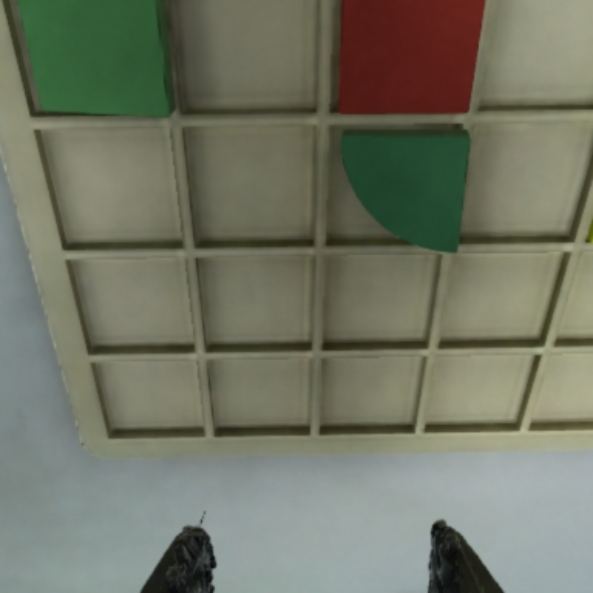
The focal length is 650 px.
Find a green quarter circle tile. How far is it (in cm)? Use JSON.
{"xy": [419, 190], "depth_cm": 13.6}
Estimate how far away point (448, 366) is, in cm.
17.3
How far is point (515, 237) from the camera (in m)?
0.150
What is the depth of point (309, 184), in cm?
14.2
